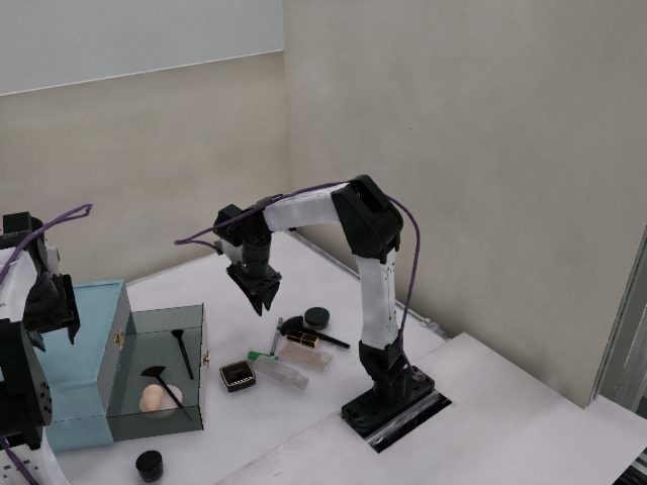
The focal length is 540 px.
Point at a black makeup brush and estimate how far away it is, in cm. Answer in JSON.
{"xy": [295, 320], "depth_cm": 132.8}
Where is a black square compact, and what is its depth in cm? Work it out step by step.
Position in the image: (246, 374)
Edges: (222, 381), (253, 370)
Size in the image = √((253 − 222)² + (381 − 370)²) = 33 px
Real size ≈ 7.0 cm
Distance from the camera = focal length × real size / size in the image = 540 × 7.0 / 33 = 114.5 cm
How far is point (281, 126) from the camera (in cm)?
163.8
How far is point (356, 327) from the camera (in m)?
1.320
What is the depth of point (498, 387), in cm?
113.5
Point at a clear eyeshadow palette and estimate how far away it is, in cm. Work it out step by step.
Position in the image: (306, 354)
Edges: (279, 347), (330, 364)
Size in the image = √((330 − 279)² + (364 − 347)²) = 54 px
Real size ≈ 12.8 cm
Distance from the camera = focal length × real size / size in the image = 540 × 12.8 / 54 = 128.0 cm
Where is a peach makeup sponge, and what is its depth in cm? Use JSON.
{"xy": [155, 395], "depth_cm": 107.4}
